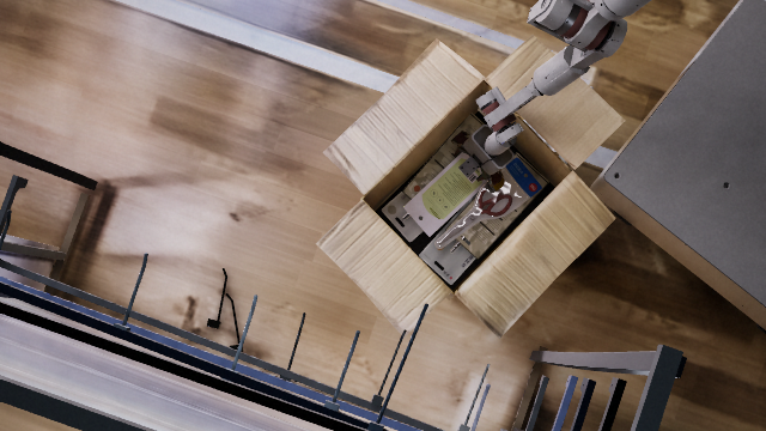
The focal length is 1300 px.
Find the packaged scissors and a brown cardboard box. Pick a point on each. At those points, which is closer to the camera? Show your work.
Packaged scissors: at (487, 200), depth ≈ 263.8 cm
Brown cardboard box: at (520, 269), depth ≈ 238.3 cm
Compare the depths: 238.3 < 263.8
Answer: brown cardboard box
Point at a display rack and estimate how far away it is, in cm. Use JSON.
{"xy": [26, 266], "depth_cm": 259.7}
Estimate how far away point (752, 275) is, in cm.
233.8
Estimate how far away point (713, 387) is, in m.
2.718
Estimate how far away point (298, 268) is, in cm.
276.9
